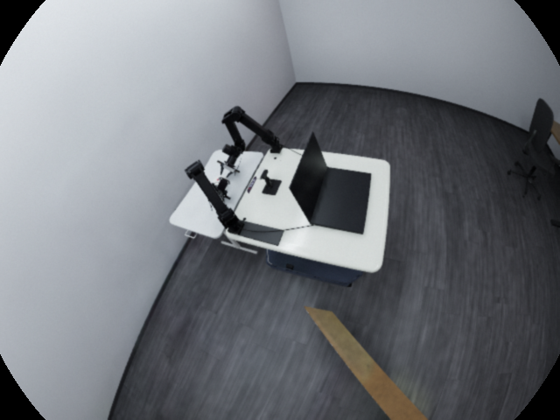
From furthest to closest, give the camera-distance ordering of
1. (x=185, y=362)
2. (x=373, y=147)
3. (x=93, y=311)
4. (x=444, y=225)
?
1. (x=373, y=147)
2. (x=444, y=225)
3. (x=185, y=362)
4. (x=93, y=311)

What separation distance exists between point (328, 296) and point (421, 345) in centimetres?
83.4

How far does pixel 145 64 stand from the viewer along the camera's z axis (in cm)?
111.9

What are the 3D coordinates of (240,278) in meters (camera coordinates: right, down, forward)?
(-0.333, 0.574, 1.734)

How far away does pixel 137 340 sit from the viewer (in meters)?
1.478

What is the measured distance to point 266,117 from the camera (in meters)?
2.917

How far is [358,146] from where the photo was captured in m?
2.331

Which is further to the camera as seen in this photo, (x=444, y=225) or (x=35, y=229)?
(x=444, y=225)

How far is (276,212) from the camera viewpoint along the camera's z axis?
1.114 m

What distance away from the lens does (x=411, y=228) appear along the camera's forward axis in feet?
5.410

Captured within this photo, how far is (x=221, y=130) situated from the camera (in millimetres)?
2143

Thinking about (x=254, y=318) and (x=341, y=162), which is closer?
(x=341, y=162)

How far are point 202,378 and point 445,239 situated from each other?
2.343 meters

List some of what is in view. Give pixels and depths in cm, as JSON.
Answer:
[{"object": "laptop", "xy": [332, 207], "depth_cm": 103.7}]

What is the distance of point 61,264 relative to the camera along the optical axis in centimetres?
85.7

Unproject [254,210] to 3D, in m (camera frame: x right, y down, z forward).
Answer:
(-0.137, 0.002, 1.150)

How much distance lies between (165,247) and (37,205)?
47.28 inches

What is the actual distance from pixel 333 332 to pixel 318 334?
0.320 metres
